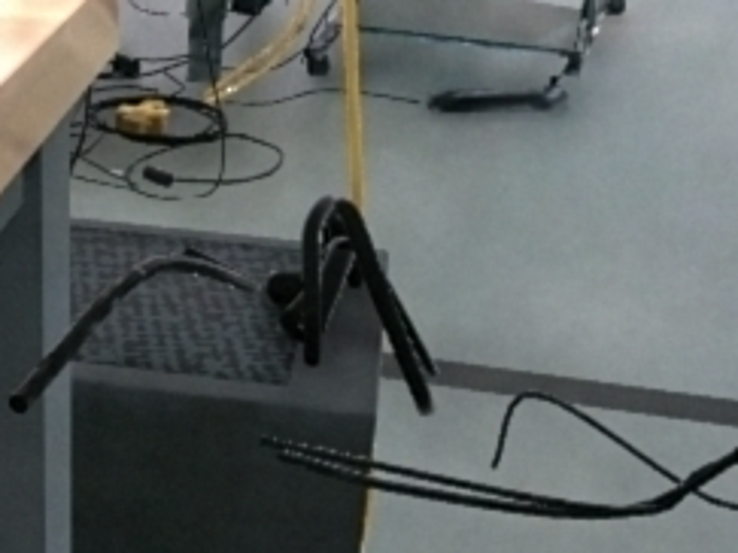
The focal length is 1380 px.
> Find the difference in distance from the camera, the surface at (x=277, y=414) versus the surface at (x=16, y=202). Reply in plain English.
It's 311 mm farther away.
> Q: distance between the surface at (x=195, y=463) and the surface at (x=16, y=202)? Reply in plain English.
My estimate is 362 mm.
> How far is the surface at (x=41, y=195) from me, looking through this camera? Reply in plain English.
Roughly 533 mm.
